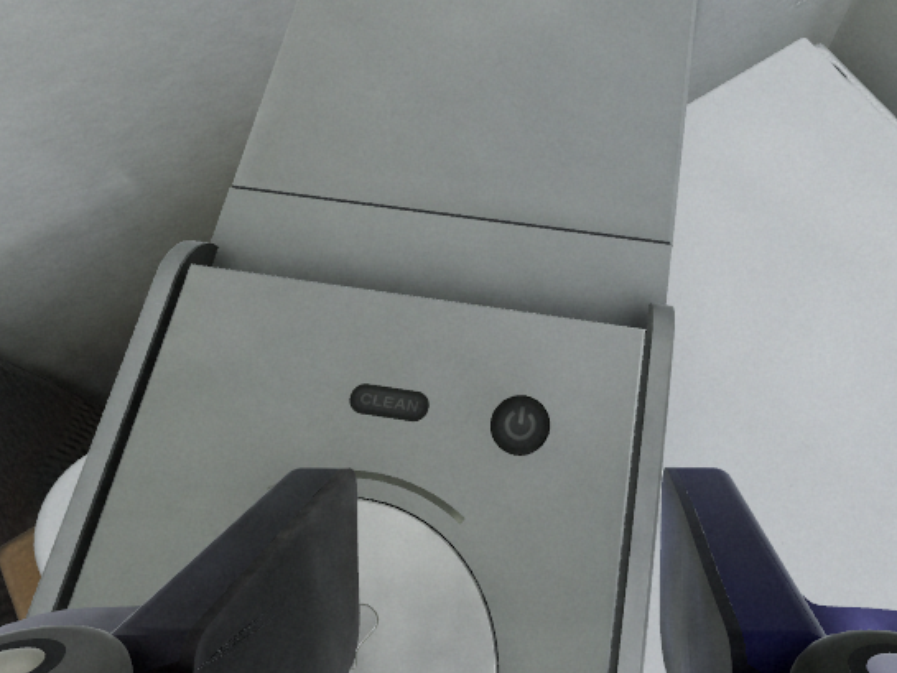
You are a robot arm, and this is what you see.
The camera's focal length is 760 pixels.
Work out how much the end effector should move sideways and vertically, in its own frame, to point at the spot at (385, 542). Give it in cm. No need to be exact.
Shift 3 centimeters to the left and 2 centimeters down.
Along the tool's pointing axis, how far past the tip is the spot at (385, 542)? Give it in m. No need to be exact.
About 0.05 meters.
